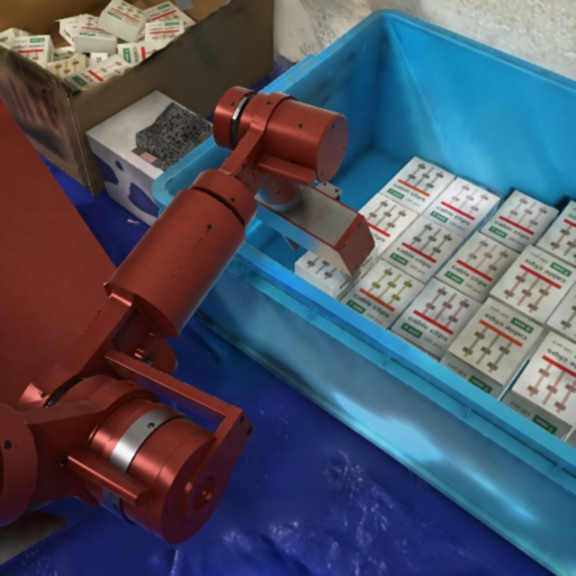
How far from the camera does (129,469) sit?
1.177 ft

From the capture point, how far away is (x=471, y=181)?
954 millimetres

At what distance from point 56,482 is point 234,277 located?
362 millimetres

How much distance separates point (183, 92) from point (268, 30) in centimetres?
19.4

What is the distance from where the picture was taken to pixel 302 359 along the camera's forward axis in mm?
730

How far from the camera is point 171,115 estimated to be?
893mm

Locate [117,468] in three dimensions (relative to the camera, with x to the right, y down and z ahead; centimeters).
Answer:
(-9.0, 9.6, 35.8)

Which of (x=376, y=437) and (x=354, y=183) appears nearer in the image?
(x=376, y=437)

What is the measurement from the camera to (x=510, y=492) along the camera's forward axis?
2.042ft

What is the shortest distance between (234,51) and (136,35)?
16.1 centimetres

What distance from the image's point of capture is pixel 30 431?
1.093 feet

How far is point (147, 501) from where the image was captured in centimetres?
34.8

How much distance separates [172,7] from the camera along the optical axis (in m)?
1.20

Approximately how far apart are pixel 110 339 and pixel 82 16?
0.86 meters

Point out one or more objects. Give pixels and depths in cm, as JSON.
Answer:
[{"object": "pack", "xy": [503, 353], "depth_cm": 72.4}]

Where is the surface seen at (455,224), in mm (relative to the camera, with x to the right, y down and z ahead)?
(224, -85, 907)

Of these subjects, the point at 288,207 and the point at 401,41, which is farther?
the point at 401,41

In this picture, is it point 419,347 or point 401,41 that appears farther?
point 401,41
